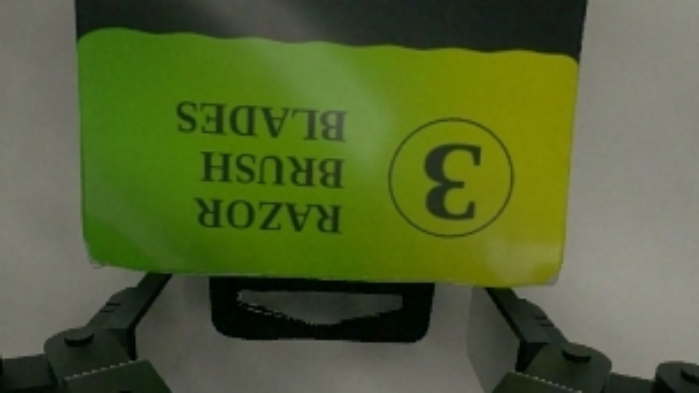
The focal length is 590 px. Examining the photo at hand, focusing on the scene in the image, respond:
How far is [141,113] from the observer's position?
11.6cm

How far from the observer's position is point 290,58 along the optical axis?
117 millimetres

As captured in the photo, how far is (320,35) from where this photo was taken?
0.12 metres

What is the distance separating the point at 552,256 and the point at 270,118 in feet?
0.21

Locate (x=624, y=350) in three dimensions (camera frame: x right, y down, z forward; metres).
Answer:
(0.083, 0.048, 0.180)

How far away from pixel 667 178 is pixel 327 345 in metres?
0.11

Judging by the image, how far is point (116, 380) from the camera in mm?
82

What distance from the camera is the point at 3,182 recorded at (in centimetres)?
16.9

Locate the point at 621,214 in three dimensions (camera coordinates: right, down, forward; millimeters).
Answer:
(79, 6, 178)

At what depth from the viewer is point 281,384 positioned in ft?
0.58

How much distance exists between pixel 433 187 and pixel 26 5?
12.8 cm

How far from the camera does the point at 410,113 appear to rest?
0.12 meters

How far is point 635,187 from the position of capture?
177 millimetres

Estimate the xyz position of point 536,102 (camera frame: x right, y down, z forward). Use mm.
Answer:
(36, -18, 120)

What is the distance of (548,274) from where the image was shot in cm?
12.1
